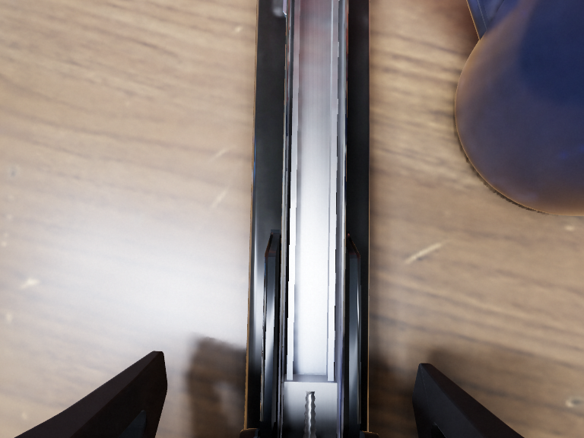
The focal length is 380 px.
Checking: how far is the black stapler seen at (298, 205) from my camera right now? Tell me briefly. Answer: 9.8 cm.
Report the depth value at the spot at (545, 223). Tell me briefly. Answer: Depth: 12.4 cm.
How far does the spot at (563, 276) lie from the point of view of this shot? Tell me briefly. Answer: Maybe 12.2 cm.
